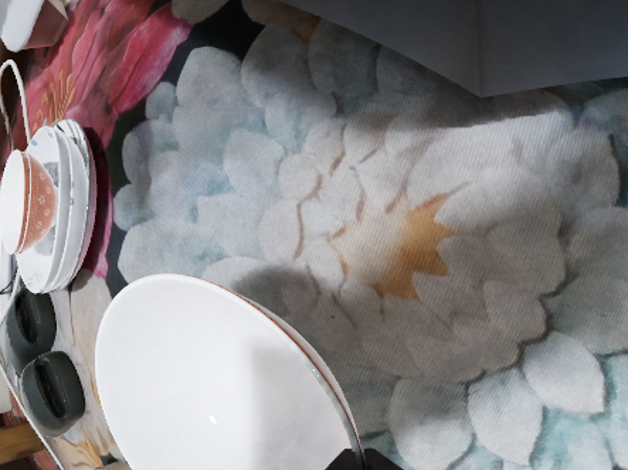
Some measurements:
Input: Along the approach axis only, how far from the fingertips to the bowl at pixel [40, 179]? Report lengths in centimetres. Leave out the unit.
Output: 17.5
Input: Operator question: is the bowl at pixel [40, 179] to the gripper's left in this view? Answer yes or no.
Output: Yes
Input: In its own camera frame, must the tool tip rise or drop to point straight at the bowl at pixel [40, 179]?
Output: up
